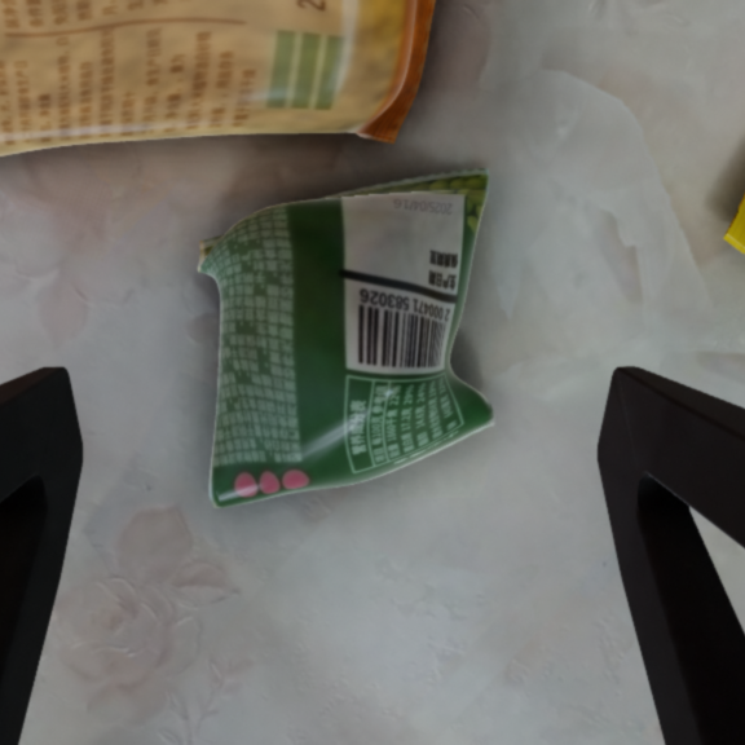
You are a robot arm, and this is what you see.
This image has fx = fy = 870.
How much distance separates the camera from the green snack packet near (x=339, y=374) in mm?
About 151mm.
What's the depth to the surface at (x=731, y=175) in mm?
About 174mm.
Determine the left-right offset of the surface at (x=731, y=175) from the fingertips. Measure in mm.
Right 79mm.
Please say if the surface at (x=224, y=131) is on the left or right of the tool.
Left.
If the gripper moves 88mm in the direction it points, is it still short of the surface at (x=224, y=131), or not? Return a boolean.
False
